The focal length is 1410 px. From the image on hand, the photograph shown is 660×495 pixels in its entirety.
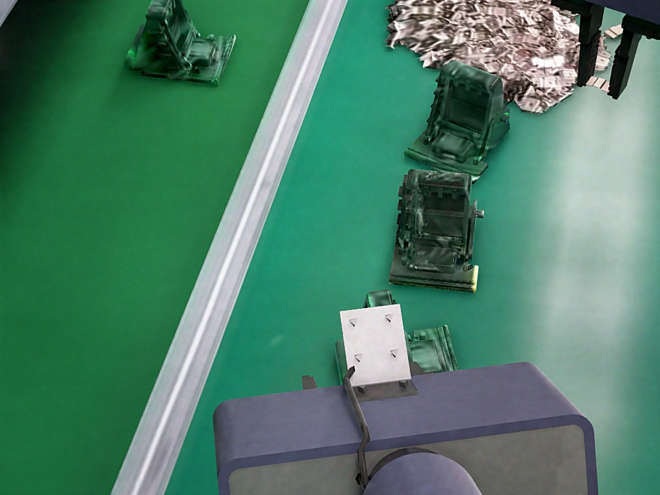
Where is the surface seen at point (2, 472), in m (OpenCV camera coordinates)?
(-0.188, 0.129, 0.810)

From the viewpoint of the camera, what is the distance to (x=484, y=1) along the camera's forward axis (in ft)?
3.623

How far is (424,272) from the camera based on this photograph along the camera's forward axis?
35.83 inches

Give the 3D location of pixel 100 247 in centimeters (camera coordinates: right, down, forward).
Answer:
(-15.3, 0.0, 93.6)

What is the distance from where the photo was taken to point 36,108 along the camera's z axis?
1.038 meters

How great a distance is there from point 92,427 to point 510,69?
0.420 metres

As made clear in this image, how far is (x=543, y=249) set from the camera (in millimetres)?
929

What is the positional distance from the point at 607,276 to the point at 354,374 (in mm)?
340

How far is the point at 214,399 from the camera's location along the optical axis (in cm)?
84.5

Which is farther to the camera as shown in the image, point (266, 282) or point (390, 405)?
point (266, 282)

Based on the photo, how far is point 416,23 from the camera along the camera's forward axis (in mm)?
1086

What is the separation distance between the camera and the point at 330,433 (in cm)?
56.4

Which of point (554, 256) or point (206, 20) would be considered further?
point (206, 20)

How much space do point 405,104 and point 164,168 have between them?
184mm

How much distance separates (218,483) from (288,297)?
0.361 metres

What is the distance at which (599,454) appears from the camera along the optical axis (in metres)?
0.812

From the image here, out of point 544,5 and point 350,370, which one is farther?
point 544,5
